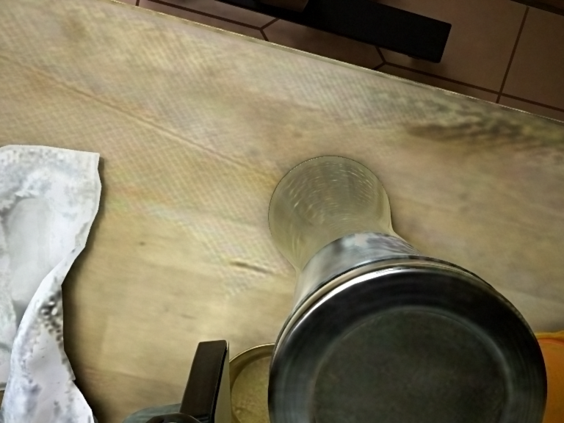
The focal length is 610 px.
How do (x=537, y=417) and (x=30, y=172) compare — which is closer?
(x=537, y=417)

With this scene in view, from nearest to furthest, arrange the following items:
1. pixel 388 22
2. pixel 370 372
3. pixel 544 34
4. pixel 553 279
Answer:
pixel 370 372 < pixel 553 279 < pixel 388 22 < pixel 544 34

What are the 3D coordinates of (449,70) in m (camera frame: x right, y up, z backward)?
(0.325, 0.273, -1.190)

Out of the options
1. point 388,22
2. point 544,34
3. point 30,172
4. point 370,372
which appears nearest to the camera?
point 370,372

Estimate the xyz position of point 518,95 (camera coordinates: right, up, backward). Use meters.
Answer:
(0.465, 0.229, -1.203)

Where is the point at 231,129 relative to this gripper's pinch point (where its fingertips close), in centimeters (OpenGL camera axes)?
(-5.5, 7.9, -14.6)

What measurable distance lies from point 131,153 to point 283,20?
0.92 metres

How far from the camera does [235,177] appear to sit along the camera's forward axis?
12.49 inches

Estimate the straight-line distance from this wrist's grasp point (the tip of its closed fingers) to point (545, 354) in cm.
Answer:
21.1

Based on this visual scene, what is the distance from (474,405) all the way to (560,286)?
223 millimetres

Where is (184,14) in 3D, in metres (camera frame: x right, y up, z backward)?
(-0.184, 0.373, -1.158)

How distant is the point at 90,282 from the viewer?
1.075 ft

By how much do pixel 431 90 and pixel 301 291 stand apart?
0.585ft

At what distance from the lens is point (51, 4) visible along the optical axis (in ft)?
0.98

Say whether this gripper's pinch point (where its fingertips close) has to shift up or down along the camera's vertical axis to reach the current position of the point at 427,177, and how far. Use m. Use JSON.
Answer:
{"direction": "up", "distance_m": 0.055}

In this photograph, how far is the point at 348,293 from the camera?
132mm

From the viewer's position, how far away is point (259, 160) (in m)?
0.32

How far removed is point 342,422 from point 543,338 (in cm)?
23.2

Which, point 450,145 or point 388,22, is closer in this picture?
point 450,145

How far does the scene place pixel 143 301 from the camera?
33.0 centimetres

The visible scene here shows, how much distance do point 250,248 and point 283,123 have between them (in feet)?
0.23

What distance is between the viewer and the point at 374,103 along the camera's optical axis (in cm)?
31.1

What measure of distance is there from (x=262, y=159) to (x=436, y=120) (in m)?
0.09

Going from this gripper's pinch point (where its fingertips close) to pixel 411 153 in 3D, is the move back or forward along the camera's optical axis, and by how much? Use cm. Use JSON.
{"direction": "forward", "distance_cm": 15.1}

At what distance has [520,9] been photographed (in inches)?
46.01

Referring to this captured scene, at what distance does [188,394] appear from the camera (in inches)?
4.85

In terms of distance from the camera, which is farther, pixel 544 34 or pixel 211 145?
pixel 544 34
